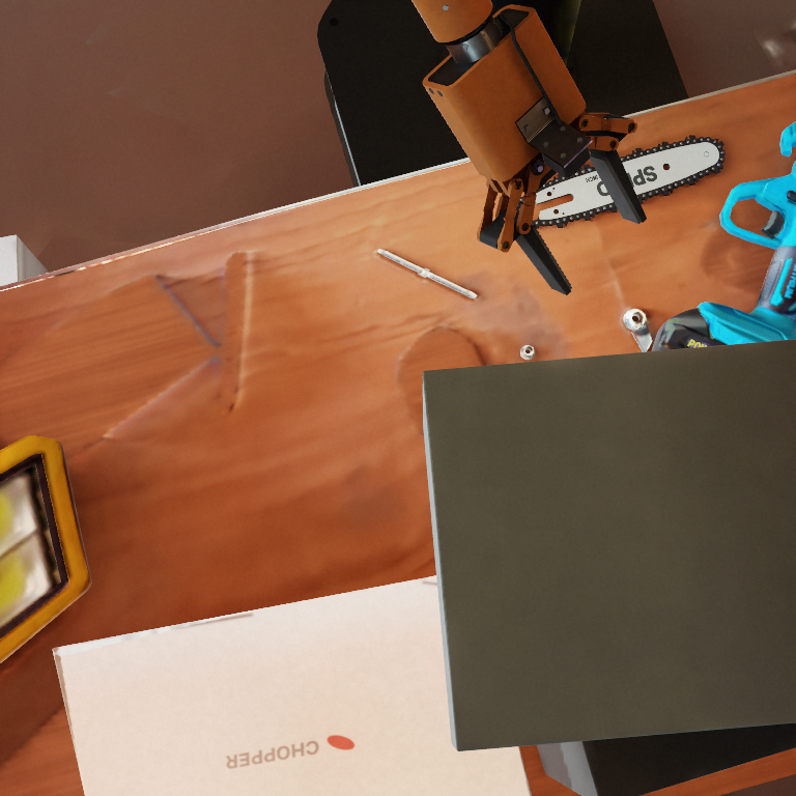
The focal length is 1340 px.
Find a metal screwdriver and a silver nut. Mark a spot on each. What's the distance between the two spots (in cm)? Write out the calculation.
Metal screwdriver: at (413, 266), depth: about 117.4 cm
Silver nut: at (640, 334), depth: about 115.9 cm
Gap across the image: about 20.5 cm
Depth gap = 117.4 - 115.9 = 1.5 cm
Straight-line distance = sqrt(gap across the image^2 + depth gap^2) = sqrt(20.5^2 + 1.5^2) = 20.6 cm
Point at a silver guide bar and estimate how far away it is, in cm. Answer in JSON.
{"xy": [690, 161], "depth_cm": 119.4}
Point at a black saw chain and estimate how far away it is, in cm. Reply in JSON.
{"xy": [690, 180], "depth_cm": 119.0}
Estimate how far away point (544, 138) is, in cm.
90.6
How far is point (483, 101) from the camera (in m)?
0.883
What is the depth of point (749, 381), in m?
0.684
